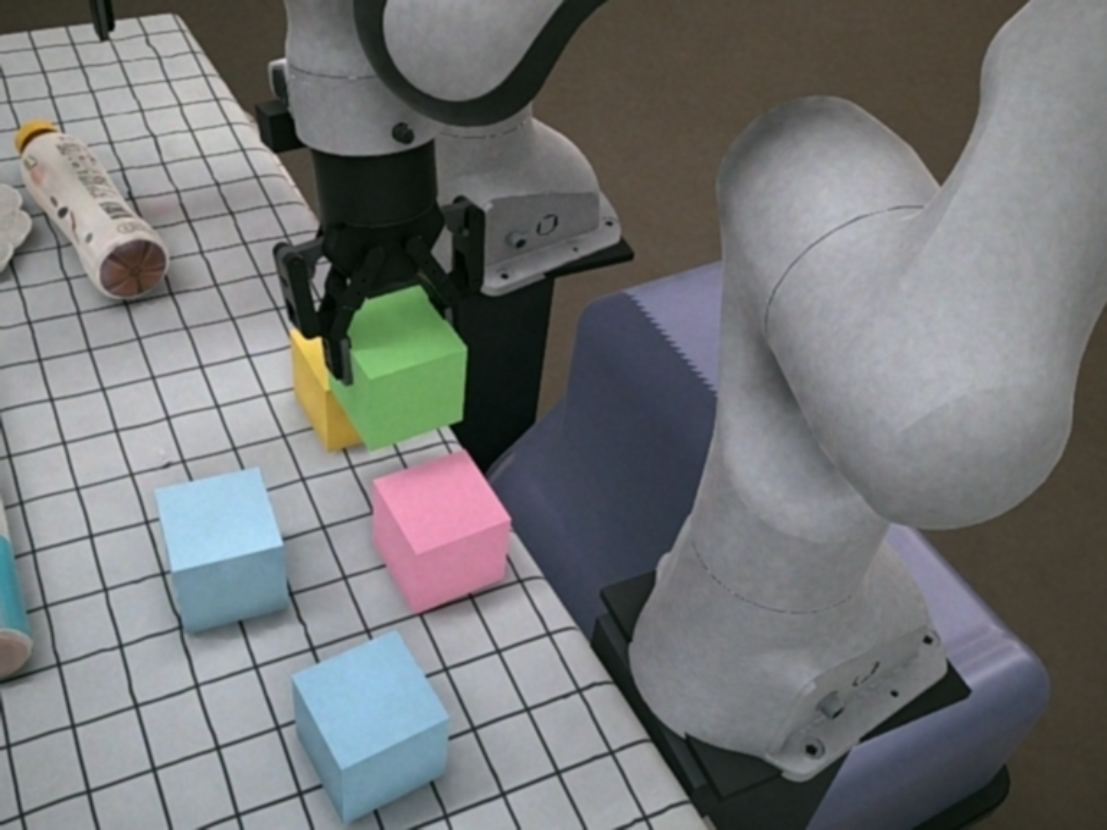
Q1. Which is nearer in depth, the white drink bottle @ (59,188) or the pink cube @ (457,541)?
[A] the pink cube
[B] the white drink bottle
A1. A

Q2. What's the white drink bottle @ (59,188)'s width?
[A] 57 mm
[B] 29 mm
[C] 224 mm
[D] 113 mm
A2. A

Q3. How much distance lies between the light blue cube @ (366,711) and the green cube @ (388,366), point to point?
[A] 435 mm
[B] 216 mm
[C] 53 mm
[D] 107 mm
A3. B

